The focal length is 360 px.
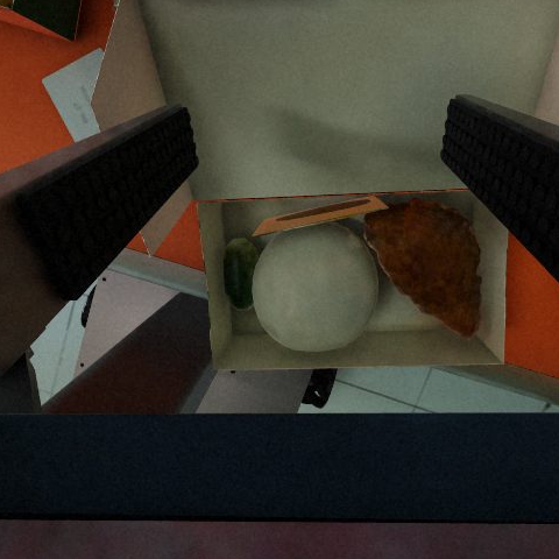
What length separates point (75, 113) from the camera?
0.245m

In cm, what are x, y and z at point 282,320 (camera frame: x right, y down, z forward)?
(0.7, 1.7, 22.8)

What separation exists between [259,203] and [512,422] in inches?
9.42

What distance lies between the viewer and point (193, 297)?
31.38 inches

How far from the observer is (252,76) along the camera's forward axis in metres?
0.153

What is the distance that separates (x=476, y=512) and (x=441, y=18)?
17.7 centimetres

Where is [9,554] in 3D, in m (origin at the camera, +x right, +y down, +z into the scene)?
(-0.011, 0.011, 0.018)

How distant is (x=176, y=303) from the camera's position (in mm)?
751

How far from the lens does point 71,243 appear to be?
0.214ft

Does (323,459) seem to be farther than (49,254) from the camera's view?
No

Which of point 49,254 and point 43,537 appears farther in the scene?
point 49,254

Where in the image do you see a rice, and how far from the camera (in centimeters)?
(304, 285), 21.8 centimeters

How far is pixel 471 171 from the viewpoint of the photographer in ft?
0.291

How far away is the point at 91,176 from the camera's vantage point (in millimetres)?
67

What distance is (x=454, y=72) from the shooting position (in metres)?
0.141

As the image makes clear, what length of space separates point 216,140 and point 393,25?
9.9cm
